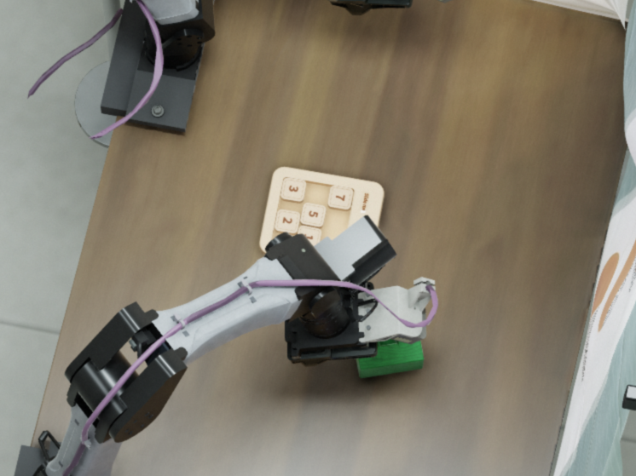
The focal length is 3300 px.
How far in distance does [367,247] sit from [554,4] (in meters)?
0.60

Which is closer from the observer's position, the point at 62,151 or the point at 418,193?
the point at 418,193

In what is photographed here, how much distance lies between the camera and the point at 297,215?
154.86 inches

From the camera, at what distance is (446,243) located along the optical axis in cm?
393.7

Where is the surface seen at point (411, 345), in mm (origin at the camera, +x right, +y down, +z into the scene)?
(109, 125, 3854)

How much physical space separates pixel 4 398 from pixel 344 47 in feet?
2.95

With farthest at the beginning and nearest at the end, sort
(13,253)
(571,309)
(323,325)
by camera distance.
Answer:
(13,253) > (571,309) > (323,325)

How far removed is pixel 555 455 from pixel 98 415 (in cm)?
130.0

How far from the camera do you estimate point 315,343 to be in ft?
12.14

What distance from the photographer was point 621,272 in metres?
3.61

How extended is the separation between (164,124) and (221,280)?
0.20 m

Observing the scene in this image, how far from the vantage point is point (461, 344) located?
12.773ft

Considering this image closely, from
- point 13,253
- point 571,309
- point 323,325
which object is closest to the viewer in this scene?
point 323,325

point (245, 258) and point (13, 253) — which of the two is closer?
point (245, 258)

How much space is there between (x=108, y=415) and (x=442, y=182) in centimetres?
68.9

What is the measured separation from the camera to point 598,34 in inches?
158.78

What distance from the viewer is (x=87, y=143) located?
4772 mm

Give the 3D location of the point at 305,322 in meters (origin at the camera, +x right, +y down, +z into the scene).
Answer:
(-0.014, 0.094, 3.662)

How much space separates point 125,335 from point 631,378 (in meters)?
0.66

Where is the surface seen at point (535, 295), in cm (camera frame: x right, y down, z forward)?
(25.8, 6.8, 391.5)

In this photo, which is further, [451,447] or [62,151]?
[62,151]

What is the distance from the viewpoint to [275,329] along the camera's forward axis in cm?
389.7

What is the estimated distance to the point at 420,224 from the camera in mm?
3945
